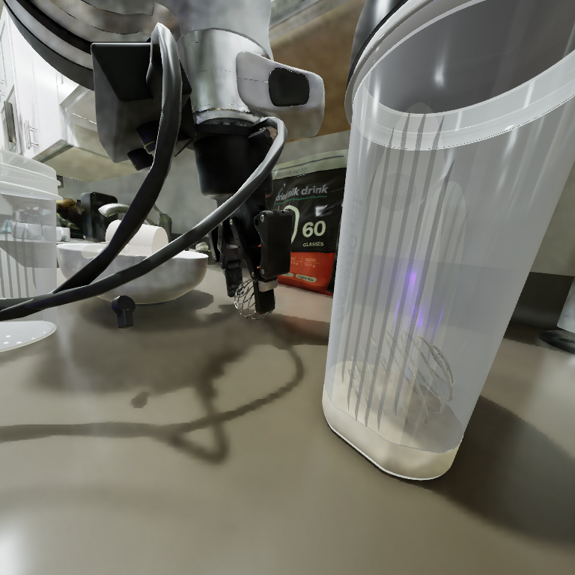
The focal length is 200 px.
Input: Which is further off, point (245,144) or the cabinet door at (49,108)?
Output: the cabinet door at (49,108)
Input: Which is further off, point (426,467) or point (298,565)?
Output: point (426,467)
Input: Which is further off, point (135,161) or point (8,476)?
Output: point (135,161)
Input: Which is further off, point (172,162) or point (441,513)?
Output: point (172,162)
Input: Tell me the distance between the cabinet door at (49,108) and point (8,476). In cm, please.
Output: 163.3 cm
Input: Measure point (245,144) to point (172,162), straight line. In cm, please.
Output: 112.2 cm
